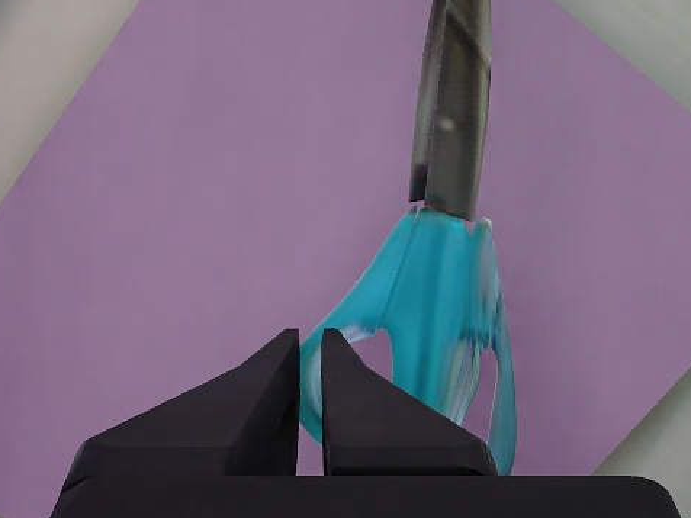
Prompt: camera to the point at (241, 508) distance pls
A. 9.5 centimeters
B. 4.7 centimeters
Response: A

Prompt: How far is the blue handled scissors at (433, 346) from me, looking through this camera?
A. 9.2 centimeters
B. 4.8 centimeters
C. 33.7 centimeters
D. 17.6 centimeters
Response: D

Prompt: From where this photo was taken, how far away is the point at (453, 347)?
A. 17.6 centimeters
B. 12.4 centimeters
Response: A

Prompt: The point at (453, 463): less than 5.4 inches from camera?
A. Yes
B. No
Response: A

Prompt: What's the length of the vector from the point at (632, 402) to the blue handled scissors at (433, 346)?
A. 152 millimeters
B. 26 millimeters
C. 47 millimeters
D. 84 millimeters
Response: D

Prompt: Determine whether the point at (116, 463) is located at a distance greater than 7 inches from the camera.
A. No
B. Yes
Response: A

